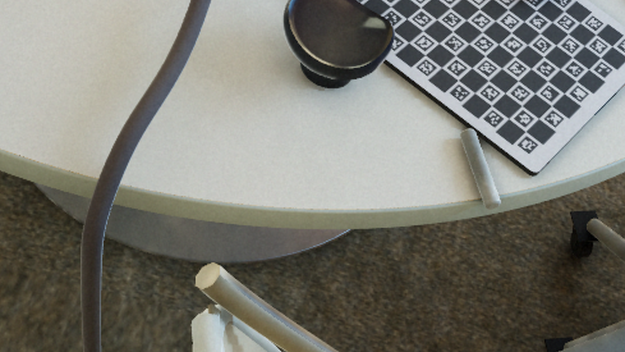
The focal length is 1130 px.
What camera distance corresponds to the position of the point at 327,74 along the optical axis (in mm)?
942

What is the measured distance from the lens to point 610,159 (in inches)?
39.50

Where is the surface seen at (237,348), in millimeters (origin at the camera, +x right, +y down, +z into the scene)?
(-44, 101, 666)

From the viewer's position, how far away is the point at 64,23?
980 mm

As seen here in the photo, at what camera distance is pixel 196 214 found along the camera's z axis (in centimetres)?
92.6

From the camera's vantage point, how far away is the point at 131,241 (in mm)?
1683

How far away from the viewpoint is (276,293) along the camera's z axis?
5.532 ft

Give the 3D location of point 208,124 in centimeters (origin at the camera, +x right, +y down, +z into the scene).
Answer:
(-8.6, -4.2, 95.0)

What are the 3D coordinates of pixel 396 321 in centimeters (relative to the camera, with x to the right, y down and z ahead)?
(12.7, 21.9, 169.4)

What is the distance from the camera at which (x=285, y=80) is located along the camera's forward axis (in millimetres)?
989

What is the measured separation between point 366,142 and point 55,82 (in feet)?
0.86

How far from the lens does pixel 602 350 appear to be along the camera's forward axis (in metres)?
1.20

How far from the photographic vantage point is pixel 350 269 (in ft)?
5.67
